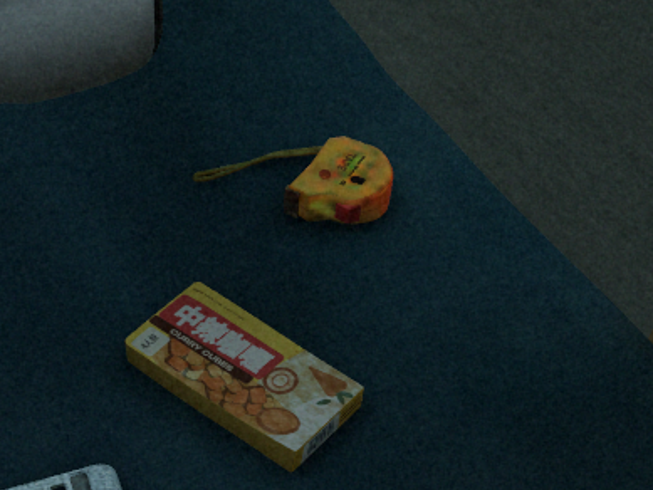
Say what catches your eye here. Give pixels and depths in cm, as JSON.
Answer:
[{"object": "yellow food box", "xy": [249, 366], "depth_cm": 95.0}, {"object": "yellow tape measure", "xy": [360, 195], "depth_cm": 106.2}]

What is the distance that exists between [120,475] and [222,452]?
0.232 feet

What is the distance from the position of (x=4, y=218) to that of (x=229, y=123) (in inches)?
8.37

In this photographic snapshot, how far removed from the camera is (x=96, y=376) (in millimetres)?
960

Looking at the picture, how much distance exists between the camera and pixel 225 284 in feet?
3.385

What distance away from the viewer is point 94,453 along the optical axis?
2.999 ft

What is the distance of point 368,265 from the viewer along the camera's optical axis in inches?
41.64

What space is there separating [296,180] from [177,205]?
0.322 ft

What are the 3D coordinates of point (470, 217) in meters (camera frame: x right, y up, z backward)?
(0.115, 0.022, -1.105)

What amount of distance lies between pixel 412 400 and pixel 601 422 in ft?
0.435

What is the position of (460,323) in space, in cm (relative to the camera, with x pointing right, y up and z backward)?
(9.9, -5.8, -102.4)

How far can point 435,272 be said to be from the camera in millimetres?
1058

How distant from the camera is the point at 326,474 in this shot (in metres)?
0.919

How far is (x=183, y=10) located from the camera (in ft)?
4.157

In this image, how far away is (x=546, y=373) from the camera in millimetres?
997

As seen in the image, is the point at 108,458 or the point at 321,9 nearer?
the point at 108,458

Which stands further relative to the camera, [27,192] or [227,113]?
[227,113]

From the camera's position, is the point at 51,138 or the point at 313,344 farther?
the point at 51,138
